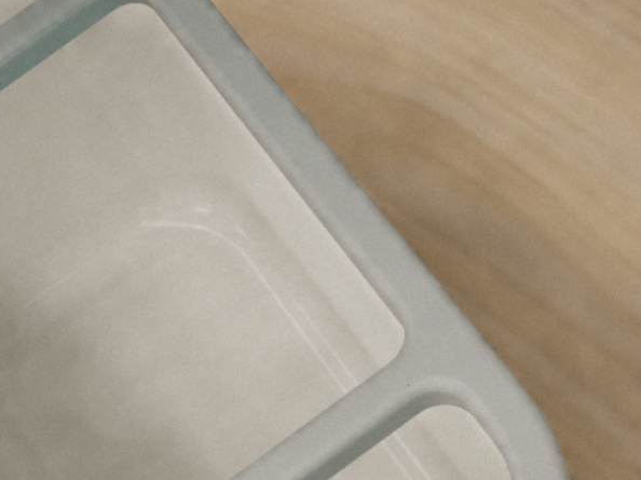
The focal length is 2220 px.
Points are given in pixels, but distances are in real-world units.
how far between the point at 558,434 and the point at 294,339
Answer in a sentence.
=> The estimated distance from the point at 294,339 to the point at 558,434 is 51 millimetres.
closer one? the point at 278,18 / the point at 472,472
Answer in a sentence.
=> In the depth comparison of the point at 278,18 and the point at 472,472, the closer one is the point at 472,472.
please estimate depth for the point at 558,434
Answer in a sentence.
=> Seen from the camera, the point at 558,434 lies at a depth of 381 millimetres.
